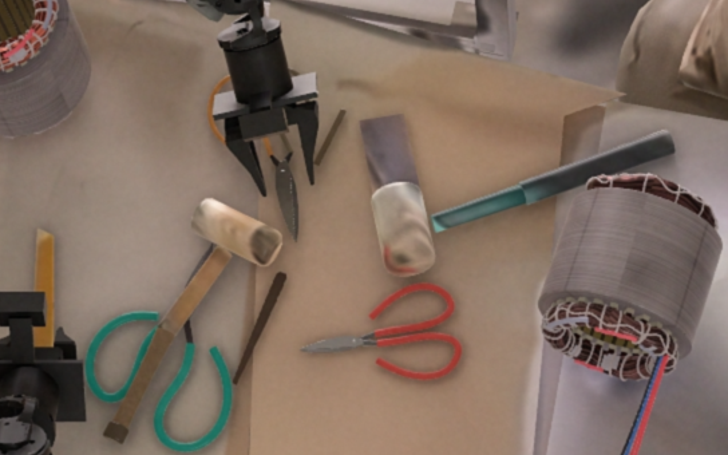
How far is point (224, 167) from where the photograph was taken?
211.7 cm

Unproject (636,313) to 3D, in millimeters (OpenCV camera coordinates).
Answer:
(243, 77, 1885)

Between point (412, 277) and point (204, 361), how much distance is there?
0.217 m

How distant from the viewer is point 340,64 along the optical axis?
215.0 cm

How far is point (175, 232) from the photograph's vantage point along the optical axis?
2093mm

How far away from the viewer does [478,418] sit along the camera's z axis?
1984mm

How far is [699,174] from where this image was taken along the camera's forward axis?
81.36 inches

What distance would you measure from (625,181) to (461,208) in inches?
7.25

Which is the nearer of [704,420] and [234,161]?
[704,420]

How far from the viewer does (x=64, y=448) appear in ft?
6.600

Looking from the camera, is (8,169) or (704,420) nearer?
(704,420)

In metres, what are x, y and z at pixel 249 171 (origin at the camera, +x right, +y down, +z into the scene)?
(-0.111, -0.054, 2.058)

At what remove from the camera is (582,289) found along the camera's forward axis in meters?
1.880

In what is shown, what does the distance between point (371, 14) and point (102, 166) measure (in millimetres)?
899

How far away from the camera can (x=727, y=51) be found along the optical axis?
247.7cm

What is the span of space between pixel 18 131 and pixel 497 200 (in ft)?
1.583

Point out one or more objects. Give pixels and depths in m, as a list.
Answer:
- wooden handled mallet (225, 228): 2.047 m
- red handled scissors (347, 343): 2.020 m
- green handled scissors (161, 435): 1.997 m
- grey motor stator (32, 87): 2.046 m
- purple strip (388, 163): 2.095 m
- teal handled mallet (518, 197): 2.047 m
